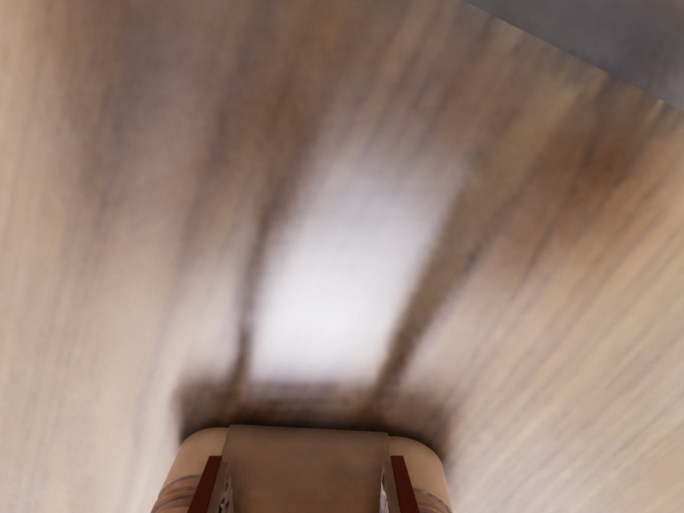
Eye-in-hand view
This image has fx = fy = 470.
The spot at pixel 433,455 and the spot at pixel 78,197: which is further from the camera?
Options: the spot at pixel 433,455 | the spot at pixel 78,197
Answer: the spot at pixel 433,455
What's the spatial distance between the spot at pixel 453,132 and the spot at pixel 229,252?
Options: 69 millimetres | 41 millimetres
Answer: 69 millimetres
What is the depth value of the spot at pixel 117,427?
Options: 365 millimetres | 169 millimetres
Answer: 169 millimetres
